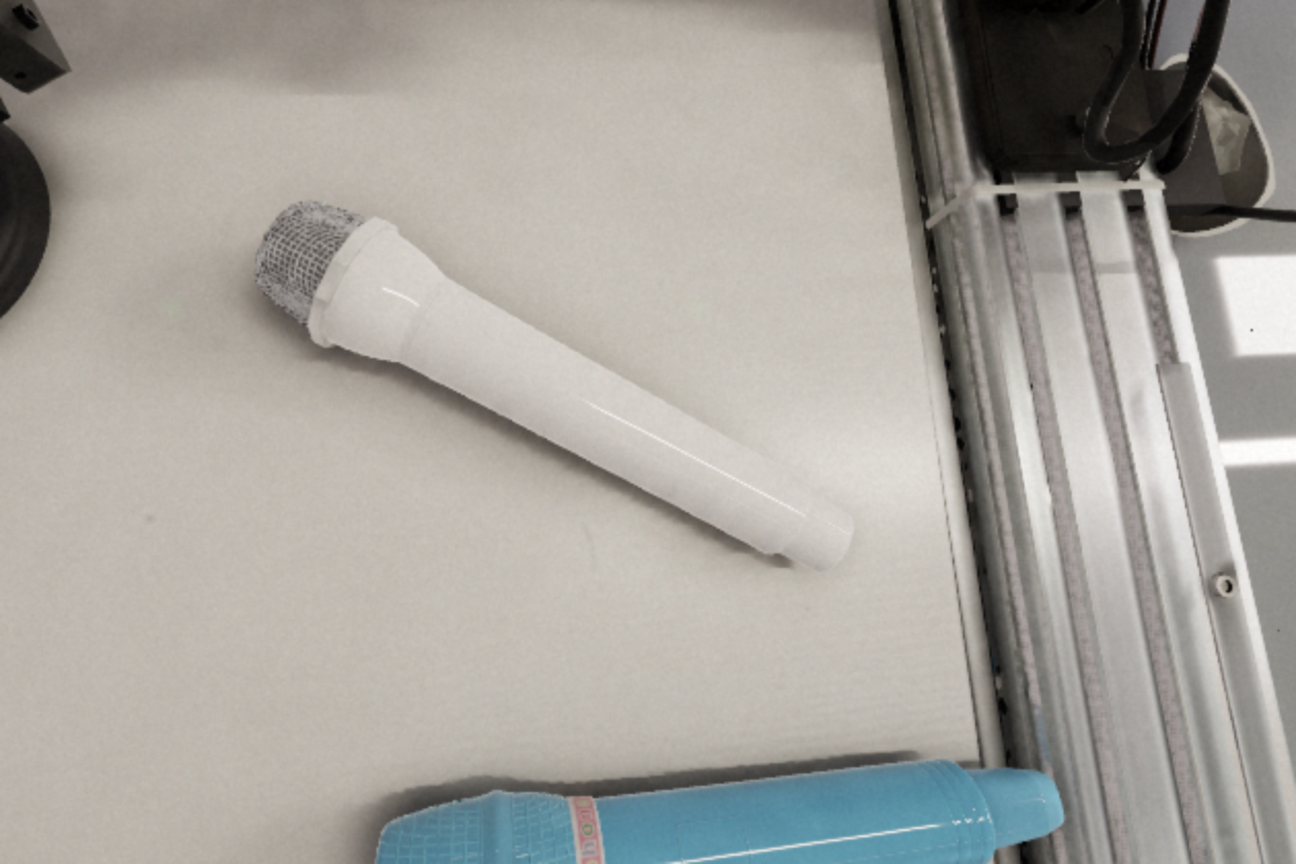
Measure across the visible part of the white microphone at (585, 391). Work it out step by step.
Actual size ~ 22.8 cm
Edge pixels: (262, 240), (849, 515)
Size in the image = sqrt((849 - 262)**2 + (515 - 240)**2) = 648 px
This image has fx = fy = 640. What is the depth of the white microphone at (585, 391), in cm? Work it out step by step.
Depth = focal length * actual size / size in the image = 640 * 22.8 / 648 = 22.5 cm
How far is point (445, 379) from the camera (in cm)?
22.6
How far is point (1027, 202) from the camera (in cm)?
27.7
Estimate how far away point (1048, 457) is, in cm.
26.6
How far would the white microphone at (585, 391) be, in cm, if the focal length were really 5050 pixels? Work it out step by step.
Depth = focal length * actual size / size in the image = 5050 * 22.8 / 648 = 177.7 cm
